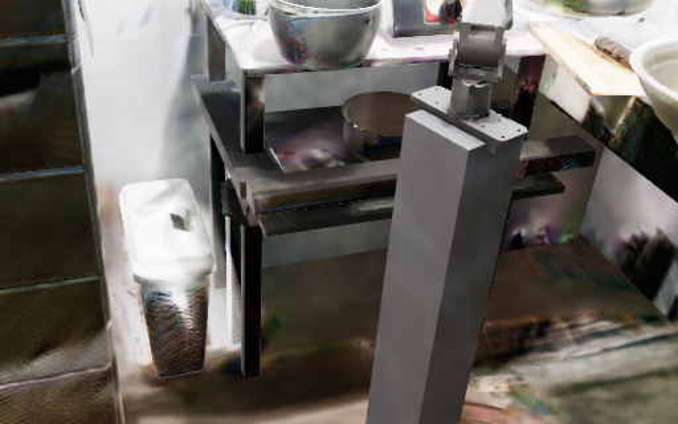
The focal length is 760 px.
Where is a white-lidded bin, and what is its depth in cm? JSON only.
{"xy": [158, 212], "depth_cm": 176.3}
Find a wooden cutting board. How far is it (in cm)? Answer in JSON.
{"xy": [571, 54], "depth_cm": 148.1}
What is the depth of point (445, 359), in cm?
144.6
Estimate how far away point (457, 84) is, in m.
1.197
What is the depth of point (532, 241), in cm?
238.3
